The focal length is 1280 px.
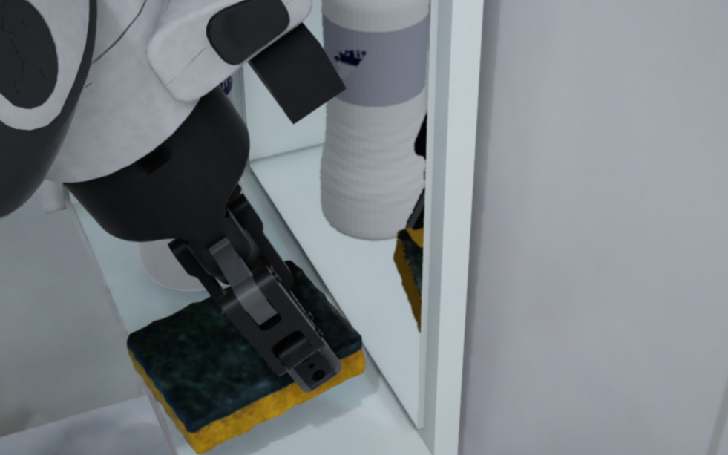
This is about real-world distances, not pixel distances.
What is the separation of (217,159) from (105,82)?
0.225 ft

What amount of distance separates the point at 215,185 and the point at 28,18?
0.495ft

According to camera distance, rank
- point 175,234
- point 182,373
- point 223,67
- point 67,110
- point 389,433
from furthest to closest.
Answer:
point 389,433, point 182,373, point 175,234, point 223,67, point 67,110

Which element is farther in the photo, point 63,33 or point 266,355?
point 266,355

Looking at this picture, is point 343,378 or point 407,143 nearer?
point 407,143

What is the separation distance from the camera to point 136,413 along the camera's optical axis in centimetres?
120.6

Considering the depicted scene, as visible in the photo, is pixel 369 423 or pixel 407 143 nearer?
pixel 407 143

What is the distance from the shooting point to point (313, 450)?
2.048 feet

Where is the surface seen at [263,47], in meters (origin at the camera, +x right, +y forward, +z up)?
(-0.038, 0.489, 0.068)

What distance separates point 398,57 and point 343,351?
0.499 ft

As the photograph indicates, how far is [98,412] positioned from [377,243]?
665mm

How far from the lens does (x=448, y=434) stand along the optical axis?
24.21 inches

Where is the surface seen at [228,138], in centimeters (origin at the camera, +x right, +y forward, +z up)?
(-5.5, 51.6, 3.6)

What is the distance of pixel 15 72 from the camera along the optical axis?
0.368 metres

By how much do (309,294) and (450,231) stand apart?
0.376 ft

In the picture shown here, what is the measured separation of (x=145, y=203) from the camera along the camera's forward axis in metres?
0.504

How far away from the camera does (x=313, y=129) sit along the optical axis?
0.659 meters

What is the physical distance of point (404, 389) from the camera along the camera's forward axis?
24.65 inches

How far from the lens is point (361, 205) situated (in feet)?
2.027

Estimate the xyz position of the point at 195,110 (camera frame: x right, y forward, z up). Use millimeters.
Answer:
(-65, 497, 45)

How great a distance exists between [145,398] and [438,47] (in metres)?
0.796

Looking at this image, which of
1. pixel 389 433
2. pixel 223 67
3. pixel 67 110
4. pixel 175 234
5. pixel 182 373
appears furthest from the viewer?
pixel 389 433

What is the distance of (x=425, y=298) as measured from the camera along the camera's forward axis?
22.55 inches
